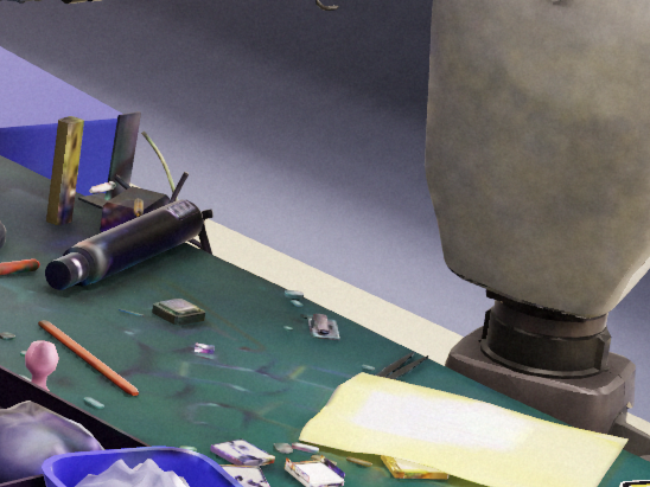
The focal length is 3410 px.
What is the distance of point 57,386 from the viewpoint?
90.10 inches

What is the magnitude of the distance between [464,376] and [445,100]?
19.9 centimetres

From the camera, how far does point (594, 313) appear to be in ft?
8.097

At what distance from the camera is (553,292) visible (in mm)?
2467

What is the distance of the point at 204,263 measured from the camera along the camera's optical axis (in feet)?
8.426

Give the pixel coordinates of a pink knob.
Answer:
(43, 366)

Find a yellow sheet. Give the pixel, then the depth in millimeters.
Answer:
(454, 440), 2293 millimeters

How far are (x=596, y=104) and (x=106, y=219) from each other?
0.425 meters

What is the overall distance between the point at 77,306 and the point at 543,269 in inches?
13.25

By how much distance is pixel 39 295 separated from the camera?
2.452 meters

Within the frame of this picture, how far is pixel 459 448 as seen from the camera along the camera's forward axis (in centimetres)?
227.8

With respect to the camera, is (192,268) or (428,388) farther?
(192,268)

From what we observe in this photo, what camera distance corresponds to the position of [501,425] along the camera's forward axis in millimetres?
2330

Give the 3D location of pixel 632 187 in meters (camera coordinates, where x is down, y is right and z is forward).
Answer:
(-0.039, 0.217, 2.402)

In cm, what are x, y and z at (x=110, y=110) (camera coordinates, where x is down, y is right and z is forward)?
(-11.8, -19.0, 301.9)

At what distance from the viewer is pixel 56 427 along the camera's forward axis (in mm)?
2103

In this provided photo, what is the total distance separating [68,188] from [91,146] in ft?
1.296

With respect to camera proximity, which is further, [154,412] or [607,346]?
[607,346]

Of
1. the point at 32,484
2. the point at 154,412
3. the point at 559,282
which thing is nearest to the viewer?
the point at 32,484
